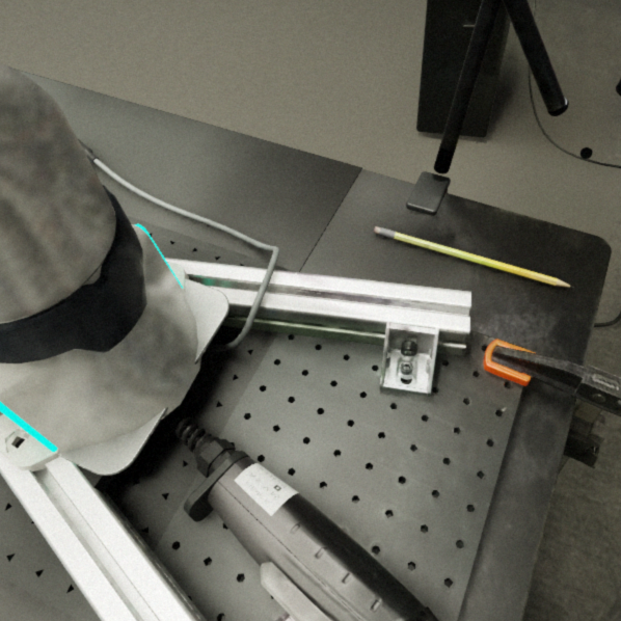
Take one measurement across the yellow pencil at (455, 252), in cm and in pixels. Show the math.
Physical size: about 19.0 cm
Edge pixels: (373, 229), (574, 287)
Size in the image = sqrt((574 - 373)^2 + (287 - 229)^2) = 209 px
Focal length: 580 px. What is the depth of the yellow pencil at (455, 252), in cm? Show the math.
Depth = focal length * physical size / size in the image = 580 * 19.0 / 209 = 52.7 cm
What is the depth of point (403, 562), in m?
0.386
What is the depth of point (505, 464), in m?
0.432
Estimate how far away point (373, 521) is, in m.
0.401
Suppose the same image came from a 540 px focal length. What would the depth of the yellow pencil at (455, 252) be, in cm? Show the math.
Depth = focal length * physical size / size in the image = 540 * 19.0 / 209 = 49.1 cm
